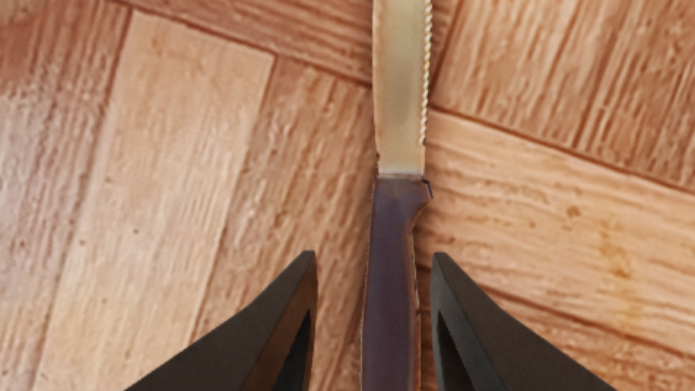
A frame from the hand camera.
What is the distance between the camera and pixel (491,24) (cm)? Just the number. 14.8
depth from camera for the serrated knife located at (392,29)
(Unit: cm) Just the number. 14.5
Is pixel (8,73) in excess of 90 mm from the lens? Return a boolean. True
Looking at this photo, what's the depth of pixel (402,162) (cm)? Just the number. 14.7
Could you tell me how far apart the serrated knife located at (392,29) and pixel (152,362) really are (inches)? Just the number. 5.4
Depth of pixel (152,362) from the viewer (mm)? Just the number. 161
